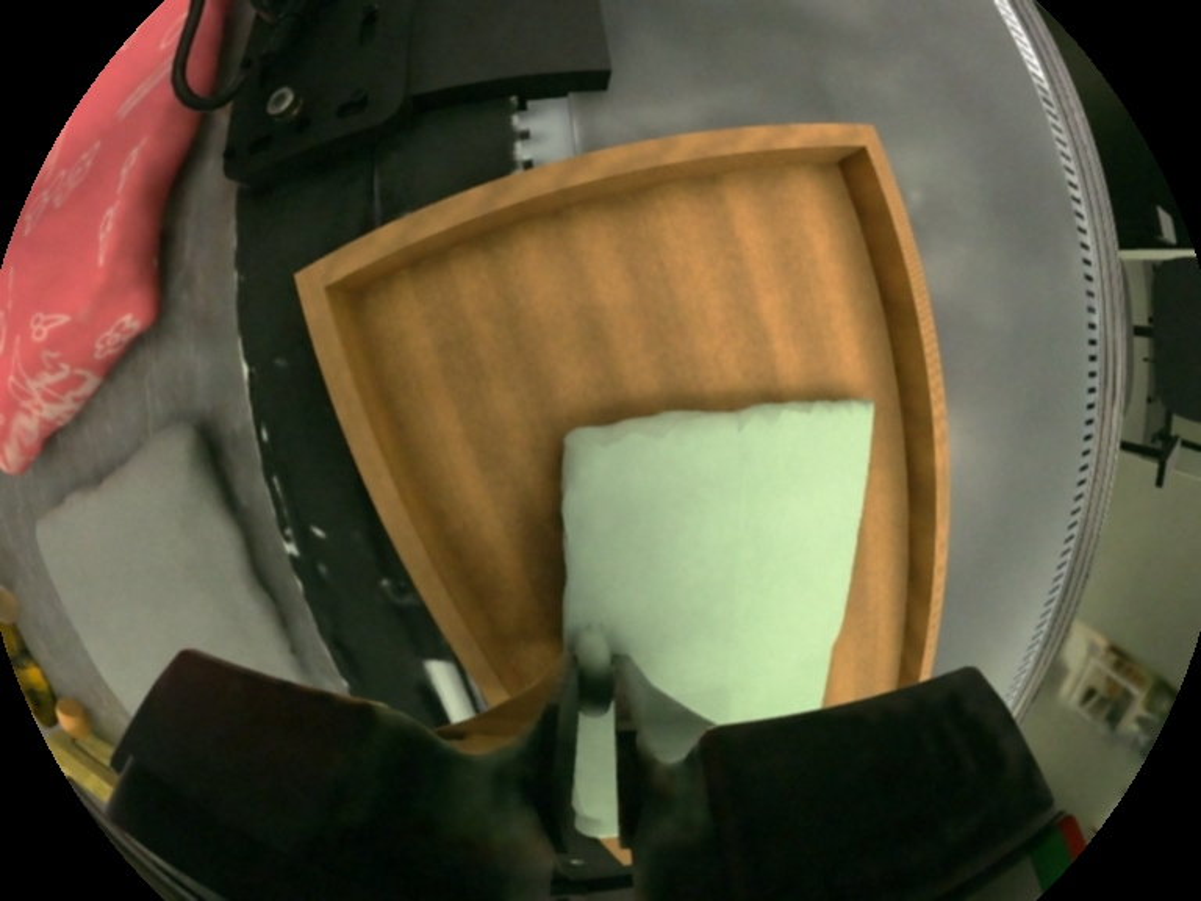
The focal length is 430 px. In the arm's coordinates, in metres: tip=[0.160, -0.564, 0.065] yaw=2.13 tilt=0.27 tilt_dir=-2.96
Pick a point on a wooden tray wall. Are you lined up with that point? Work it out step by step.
Wooden tray wall: at (382, 257)
Going straight down, the gripper lands at: (586, 615)
Gap right in the image ≈ -0.052 m
Gap up in the image ≈ 0.111 m
Image right, in the arm's axes = (cos(yaw), sin(yaw)) = (cos(2.13), sin(2.13)) = (-0.531, 0.848)
Image up, in the arm's axes = (-sin(yaw), cos(yaw)) = (-0.848, -0.531)
Move = gap right × image right + gap up × image up = -0.052 × (-0.531, 0.848) + 0.111 × (-0.848, -0.531) = (-0.067, -0.103) m
New position = tip + move = (0.160, -0.564) + (-0.067, -0.103) = (0.093, -0.667) m
Length of the move = √((-0.067)² + (-0.103)²) = 0.123 m
Lined up (within 0.02 m)? 0.123 ≥ 0.02, so no
